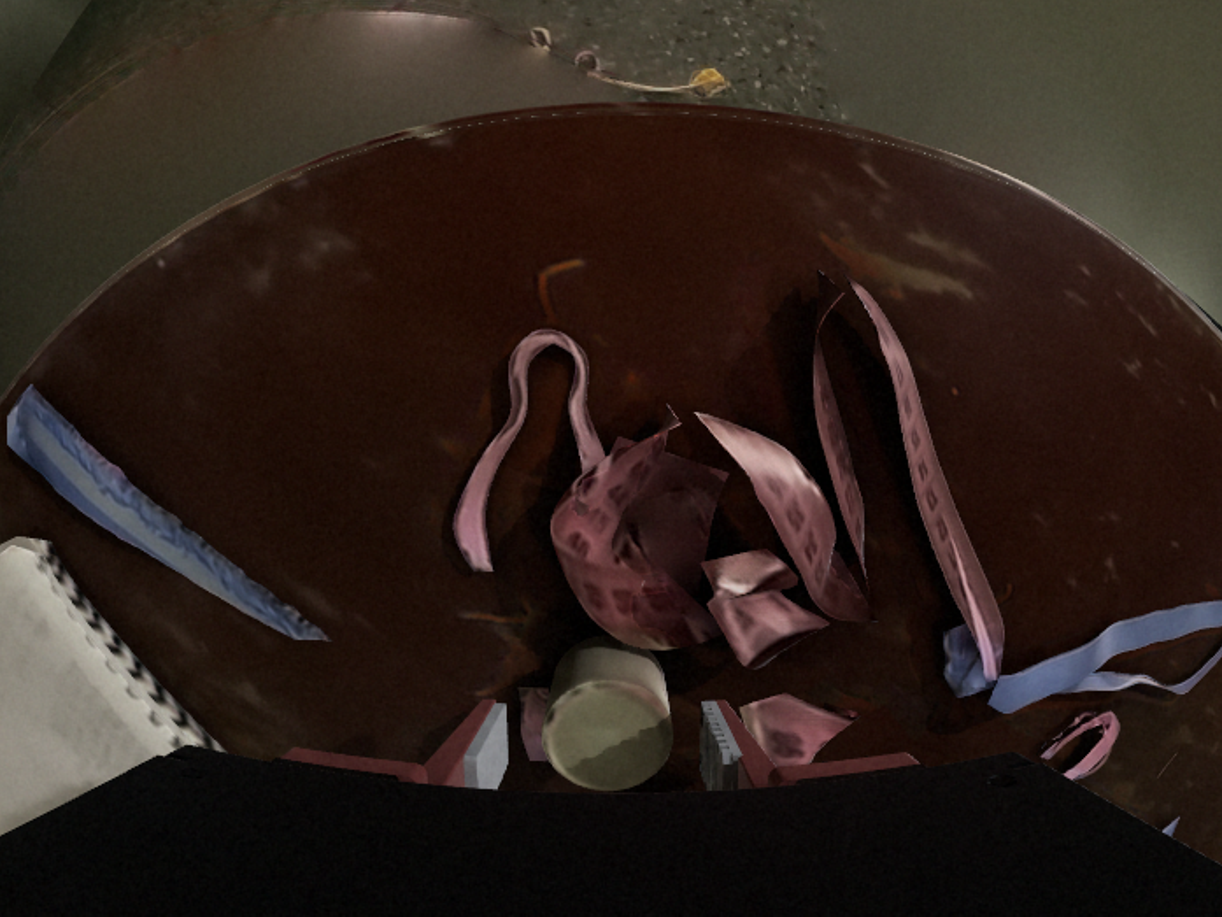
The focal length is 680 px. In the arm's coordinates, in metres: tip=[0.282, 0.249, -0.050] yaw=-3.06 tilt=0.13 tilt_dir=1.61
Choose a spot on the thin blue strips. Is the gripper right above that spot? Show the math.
Thin blue strips: at (1066, 675)
Going straight down, the gripper lands at: (603, 729)
Error right in the picture ≈ 0.173 m
Error up in the picture ≈ -0.012 m (as if seen from straight overhead; perspective puts the point's pixel above the landing spot)
Picture right, in the arm's axes = (cos(yaw), sin(yaw)) = (cos(-3.06), sin(-3.06)) = (-0.997, -0.082)
Picture up, in the arm's axes = (-sin(yaw), cos(yaw)) = (0.082, -0.997)
Move = error right · picture right + error up · picture up = 0.173 · (-0.997, -0.082) + (-0.012) · (0.082, -0.997) = (-0.173, -0.002) m
Target = tip + move = (0.282, 0.249) + (-0.173, -0.002) = (0.109, 0.247) m
Distance to move = √((-0.173)² + (-0.002)²) = 0.173 m
Lined up (within 0.02 m)? 0.173 ≥ 0.02, so no
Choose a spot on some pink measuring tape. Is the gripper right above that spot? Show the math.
Pink measuring tape: at (649, 575)
Going straight down, the gripper lands at: (603, 729)
Error right in the picture ≈ 0.014 m
Error up in the picture ≈ 0.036 m
Picture right, in the arm's axes = (cos(yaw), sin(yaw)) = (cos(-3.06), sin(-3.06)) = (-0.997, -0.082)
Picture up, in the arm's axes = (-sin(yaw), cos(yaw)) = (0.082, -0.997)
Move = error right · picture right + error up · picture up = 0.014 · (-0.997, -0.082) + 0.036 · (0.082, -0.997) = (-0.011, -0.037) m
Target = tip + move = (0.282, 0.249) + (-0.011, -0.037) = (0.271, 0.212) m
Distance to move = √((-0.011)² + (-0.037)²) = 0.039 m
Lined up (within 0.02 m)? 0.039 ≥ 0.02, so no
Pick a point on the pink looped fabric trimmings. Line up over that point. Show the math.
Pink looped fabric trimmings: at (1082, 768)
Going straight down, the gripper lands at: (603, 729)
Error right in the picture ≈ 0.194 m
Error up in the picture ≈ -0.059 m
Picture right, in the arm's axes = (cos(yaw), sin(yaw)) = (cos(-3.06), sin(-3.06)) = (-0.997, -0.082)
Picture up, in the arm's axes = (-sin(yaw), cos(yaw)) = (0.082, -0.997)
Move = error right · picture right + error up · picture up = 0.194 · (-0.997, -0.082) + (-0.059) · (0.082, -0.997) = (-0.198, 0.043) m
Target = tip + move = (0.282, 0.249) + (-0.198, 0.043) = (0.084, 0.292) m
Distance to move = √((-0.198)² + 0.043²) = 0.203 m
Lined up before the move (within 0.02 m)? 0.203 ≥ 0.02, so no
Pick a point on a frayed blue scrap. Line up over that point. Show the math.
Frayed blue scrap: at (160, 533)
Going straight down, the gripper lands at: (603, 729)
Error right in the picture ≈ -0.164 m
Error up in the picture ≈ 0.041 m
Picture right, in the arm's axes = (cos(yaw), sin(yaw)) = (cos(-3.06), sin(-3.06)) = (-0.997, -0.082)
Picture up, in the arm's axes = (-sin(yaw), cos(yaw)) = (0.082, -0.997)
Move = error right · picture right + error up · picture up = -0.164 · (-0.997, -0.082) + 0.041 · (0.082, -0.997) = (0.167, -0.027) m
Target = tip + move = (0.282, 0.249) + (0.167, -0.027) = (0.449, 0.222) m
Distance to move = √(0.167² + (-0.027)²) = 0.169 m
Lined up before the move (within 0.02 m)? 0.169 ≥ 0.02, so no
